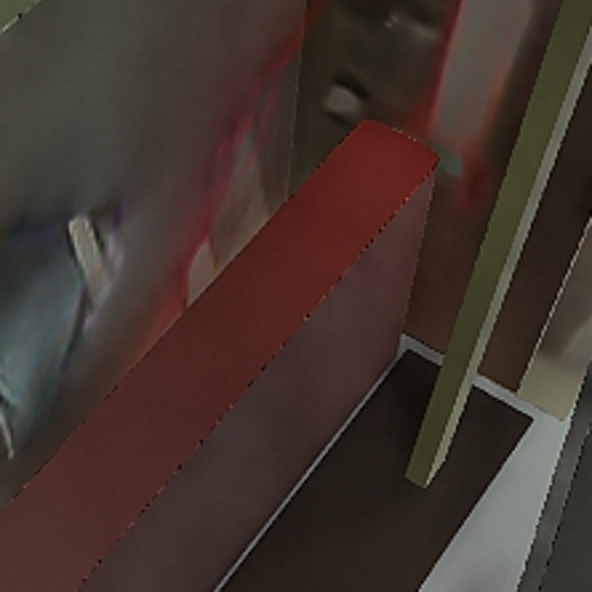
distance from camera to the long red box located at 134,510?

69.4 cm.

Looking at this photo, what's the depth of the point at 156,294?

84.9 cm.

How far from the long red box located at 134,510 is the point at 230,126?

24.2 cm.

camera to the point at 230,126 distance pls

82.5 cm.

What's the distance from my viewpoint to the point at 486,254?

74.0 cm.

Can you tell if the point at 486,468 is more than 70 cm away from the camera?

Yes.

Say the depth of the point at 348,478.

93.7 cm.

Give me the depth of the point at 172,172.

78.6 cm.

